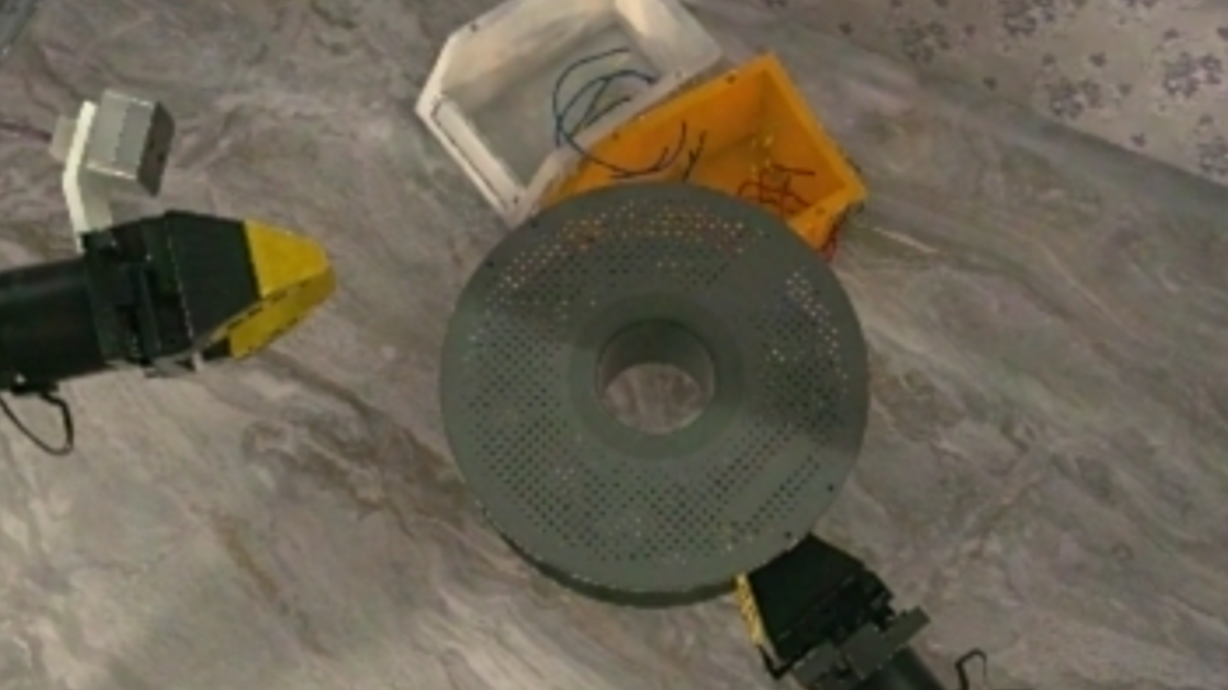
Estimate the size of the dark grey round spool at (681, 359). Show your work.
Physical size ≈ 20.1 cm
Edges: (502, 539), (802, 238)
Apparent size = sqrt((802 - 502)^2 + (539 - 238)^2) = 425 px
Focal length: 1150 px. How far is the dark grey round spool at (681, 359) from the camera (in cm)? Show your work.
Distance = focal length * physical size / apparent size = 1150 * 20.1 / 425 = 54.4 cm
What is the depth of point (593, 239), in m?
0.55
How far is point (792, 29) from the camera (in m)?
0.88
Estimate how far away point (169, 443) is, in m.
0.76
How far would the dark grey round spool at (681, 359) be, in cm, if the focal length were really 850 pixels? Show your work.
Distance = focal length * physical size / apparent size = 850 * 20.1 / 425 = 40.2 cm
